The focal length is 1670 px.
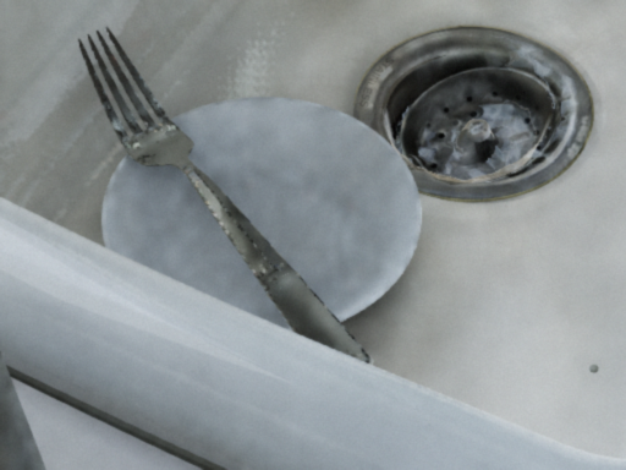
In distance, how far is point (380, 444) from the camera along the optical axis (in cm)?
45.5

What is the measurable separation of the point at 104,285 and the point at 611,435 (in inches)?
10.85

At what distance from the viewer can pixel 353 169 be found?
75.3 cm

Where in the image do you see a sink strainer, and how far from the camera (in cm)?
(407, 118), 83.5 cm

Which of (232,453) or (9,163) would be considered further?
(9,163)

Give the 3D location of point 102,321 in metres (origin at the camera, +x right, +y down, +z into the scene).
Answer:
(-0.061, 0.025, 0.483)

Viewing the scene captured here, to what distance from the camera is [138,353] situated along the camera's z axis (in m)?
0.476

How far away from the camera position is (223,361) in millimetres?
472

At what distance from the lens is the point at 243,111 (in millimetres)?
760

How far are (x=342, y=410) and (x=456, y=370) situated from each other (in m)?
0.250

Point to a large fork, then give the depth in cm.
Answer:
(245, 240), 69.4 cm

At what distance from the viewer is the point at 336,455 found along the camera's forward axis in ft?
1.495

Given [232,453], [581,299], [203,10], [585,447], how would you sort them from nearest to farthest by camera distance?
[232,453], [585,447], [581,299], [203,10]

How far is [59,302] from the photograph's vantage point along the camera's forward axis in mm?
487

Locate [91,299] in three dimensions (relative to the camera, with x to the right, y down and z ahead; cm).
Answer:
(-6.5, 1.9, 48.7)

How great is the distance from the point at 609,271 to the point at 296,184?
0.146 meters

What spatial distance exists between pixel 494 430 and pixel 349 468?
4.2 cm

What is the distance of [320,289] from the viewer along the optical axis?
2.388 ft

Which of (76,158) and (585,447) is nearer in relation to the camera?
(585,447)
